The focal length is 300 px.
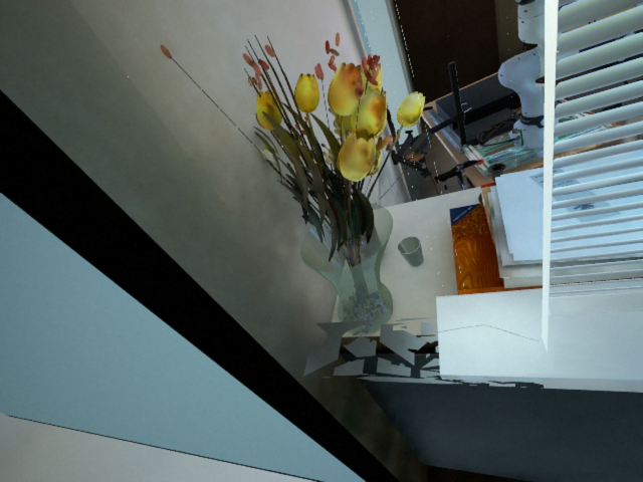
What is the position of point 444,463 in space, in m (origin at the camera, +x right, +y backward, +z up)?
(0.482, -1.183, -0.871)

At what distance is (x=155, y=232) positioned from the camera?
0.356m

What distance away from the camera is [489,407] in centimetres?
75.6

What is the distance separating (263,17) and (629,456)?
1.401m

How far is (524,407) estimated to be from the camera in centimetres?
71.5

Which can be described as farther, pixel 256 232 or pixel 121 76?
pixel 256 232

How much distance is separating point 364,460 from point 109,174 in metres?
0.965

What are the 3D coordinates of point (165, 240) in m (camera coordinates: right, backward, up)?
(-0.189, -0.366, 0.001)

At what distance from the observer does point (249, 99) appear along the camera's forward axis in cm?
57.6

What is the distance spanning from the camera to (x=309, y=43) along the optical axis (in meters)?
0.903

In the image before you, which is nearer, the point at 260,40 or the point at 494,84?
the point at 260,40

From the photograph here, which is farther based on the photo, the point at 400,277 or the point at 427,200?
the point at 427,200

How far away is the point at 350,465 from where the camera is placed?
963 millimetres

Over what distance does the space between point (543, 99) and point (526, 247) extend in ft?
3.439

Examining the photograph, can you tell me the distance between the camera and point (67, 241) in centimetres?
39.6

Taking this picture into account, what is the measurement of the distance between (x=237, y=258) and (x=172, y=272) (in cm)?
10.3

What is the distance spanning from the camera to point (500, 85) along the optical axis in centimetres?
175.9
